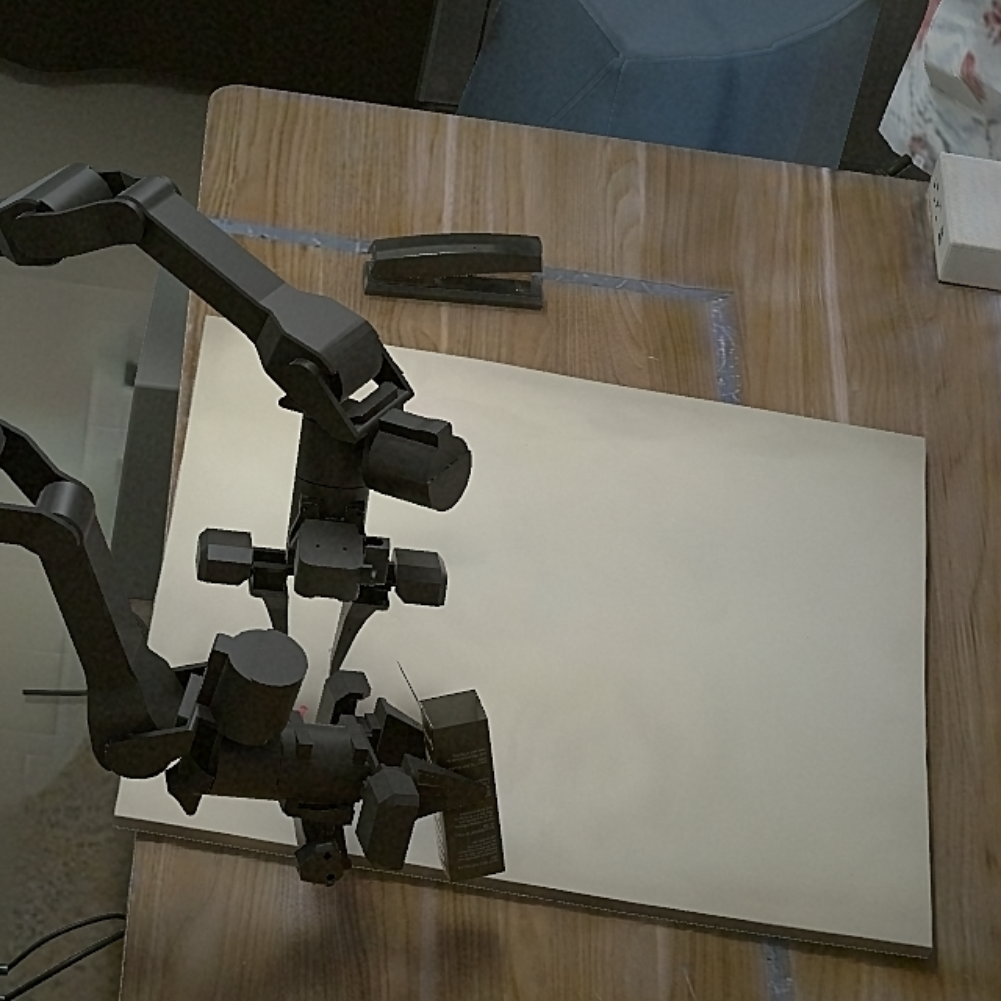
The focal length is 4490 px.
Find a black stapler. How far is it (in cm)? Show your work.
Pixel: (405, 276)
Opposite edges: (366, 261), (533, 272)
Apparent span = sqrt((533 - 366)**2 + (272 - 261)**2) = 167 px
Physical span ~ 14.5 cm
Depth = focal length * physical span / apparent span = 4490 * 14.5 / 167 = 389.9 cm
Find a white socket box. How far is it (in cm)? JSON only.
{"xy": [959, 193], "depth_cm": 401.3}
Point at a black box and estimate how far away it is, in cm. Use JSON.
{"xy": [457, 731], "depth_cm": 317.9}
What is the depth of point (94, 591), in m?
3.08
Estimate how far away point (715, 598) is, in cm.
359.1
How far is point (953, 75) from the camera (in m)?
4.10
